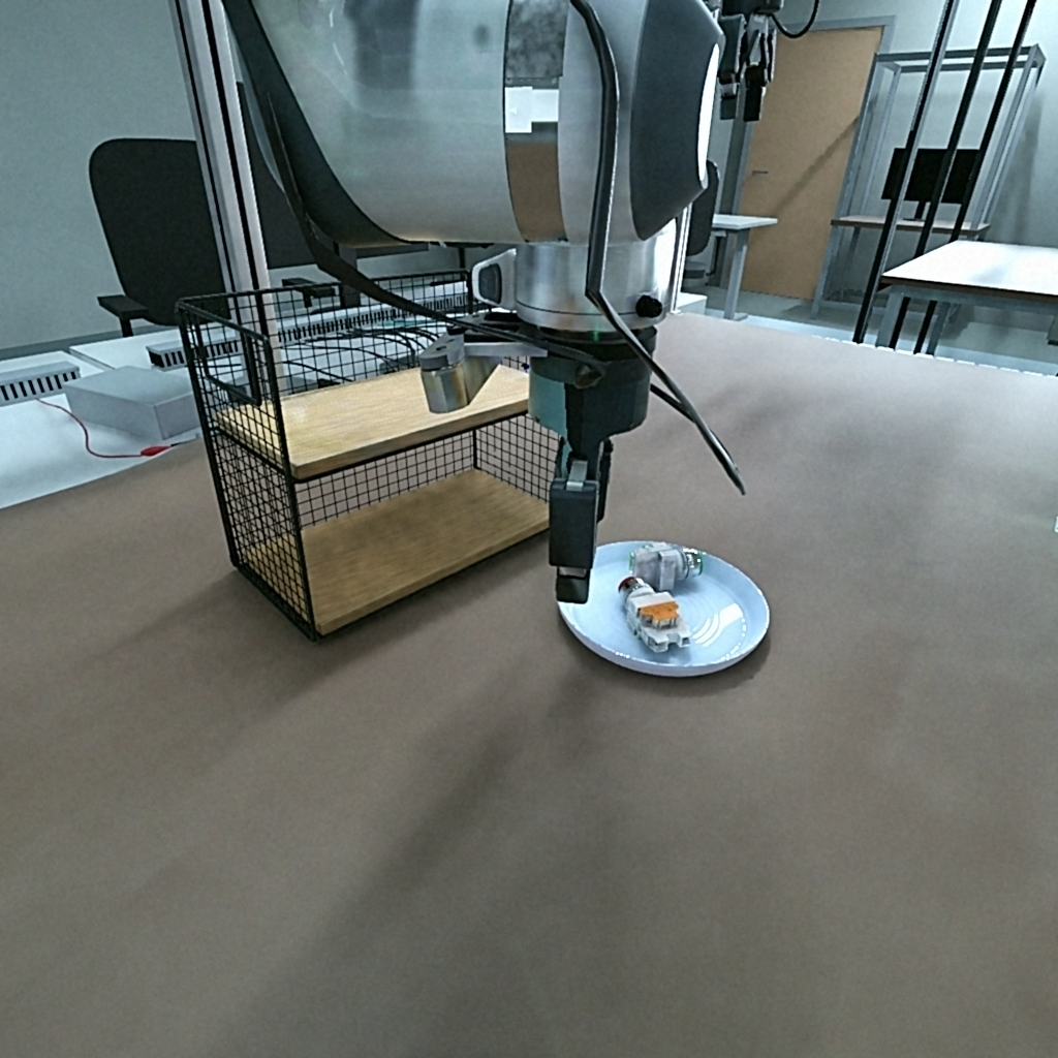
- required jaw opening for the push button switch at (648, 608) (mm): 45
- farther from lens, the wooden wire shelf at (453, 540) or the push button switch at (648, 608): wooden wire shelf
